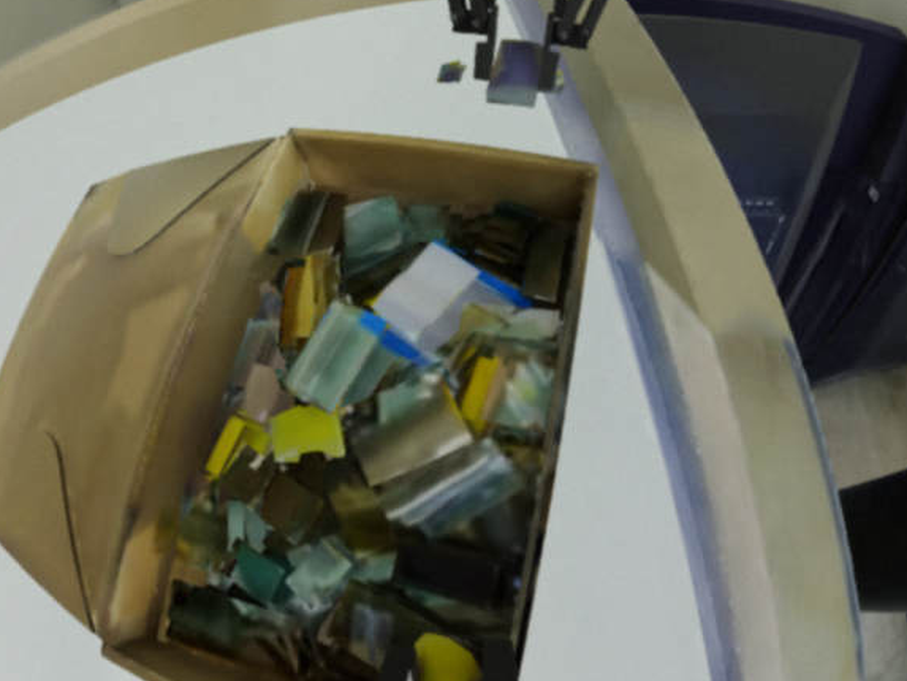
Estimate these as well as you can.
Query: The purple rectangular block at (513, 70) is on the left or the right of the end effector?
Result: right
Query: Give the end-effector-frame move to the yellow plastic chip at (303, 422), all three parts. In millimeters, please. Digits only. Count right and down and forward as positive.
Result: [-61, -48, +75]
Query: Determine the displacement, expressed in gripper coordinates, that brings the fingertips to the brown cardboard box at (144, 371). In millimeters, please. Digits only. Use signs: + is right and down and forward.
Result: [-127, -67, +63]
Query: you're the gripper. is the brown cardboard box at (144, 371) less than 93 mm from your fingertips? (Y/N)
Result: N.
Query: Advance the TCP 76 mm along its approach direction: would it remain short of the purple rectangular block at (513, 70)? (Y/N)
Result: Y.
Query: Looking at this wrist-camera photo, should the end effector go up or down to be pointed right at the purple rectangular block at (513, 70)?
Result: up
